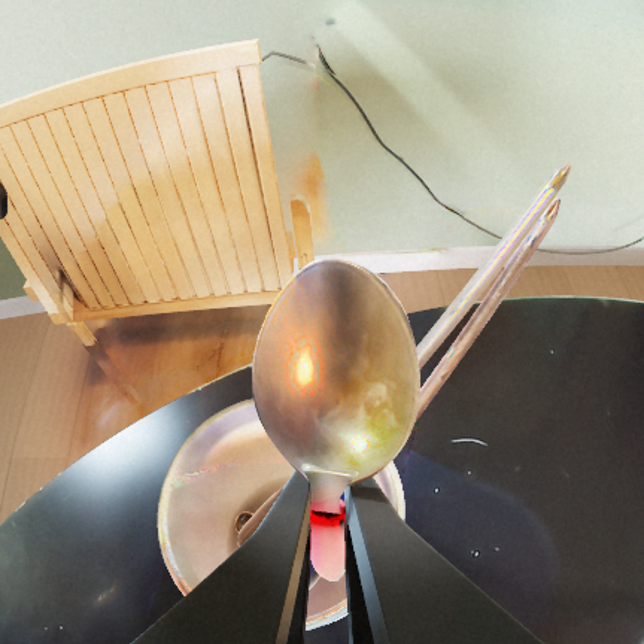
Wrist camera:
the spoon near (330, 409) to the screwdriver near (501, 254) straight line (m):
0.065
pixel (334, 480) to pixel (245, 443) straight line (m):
0.094
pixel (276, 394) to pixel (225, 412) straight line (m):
0.088
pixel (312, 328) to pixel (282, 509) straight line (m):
0.037
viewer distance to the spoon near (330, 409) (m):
0.075
